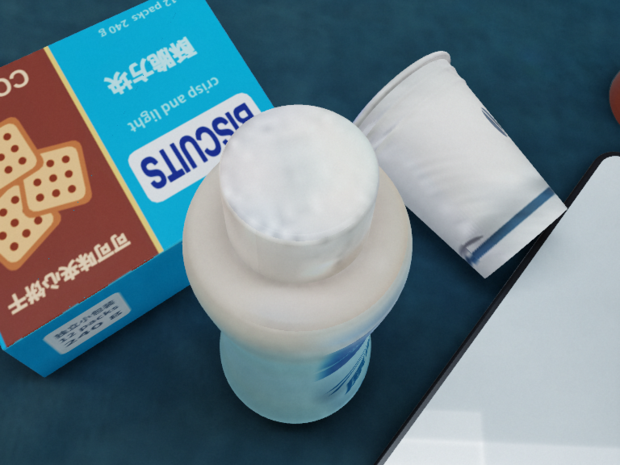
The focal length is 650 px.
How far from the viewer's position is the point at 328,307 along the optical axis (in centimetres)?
17.1

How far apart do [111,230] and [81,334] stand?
0.167ft

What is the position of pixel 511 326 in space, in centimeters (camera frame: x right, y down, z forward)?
(9.9, 4.6, 31.7)

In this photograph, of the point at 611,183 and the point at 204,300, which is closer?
the point at 204,300

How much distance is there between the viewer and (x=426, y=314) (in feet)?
1.063

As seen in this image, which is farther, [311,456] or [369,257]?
[311,456]

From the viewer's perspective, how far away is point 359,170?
156 millimetres

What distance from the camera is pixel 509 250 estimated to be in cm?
29.3

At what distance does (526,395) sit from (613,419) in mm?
41

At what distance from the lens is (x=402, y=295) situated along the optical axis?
0.328 m

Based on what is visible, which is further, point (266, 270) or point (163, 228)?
point (163, 228)

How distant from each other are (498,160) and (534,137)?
3.54 inches

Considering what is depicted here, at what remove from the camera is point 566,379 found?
12.09 inches

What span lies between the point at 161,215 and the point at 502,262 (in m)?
0.156

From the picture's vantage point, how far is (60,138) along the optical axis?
30.3cm

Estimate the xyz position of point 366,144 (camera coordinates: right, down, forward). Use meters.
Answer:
(0.014, -0.022, 0.160)

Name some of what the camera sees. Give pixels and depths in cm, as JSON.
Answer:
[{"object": "white paper cup", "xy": [450, 136], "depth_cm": 29.6}]

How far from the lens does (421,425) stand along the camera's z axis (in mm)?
296
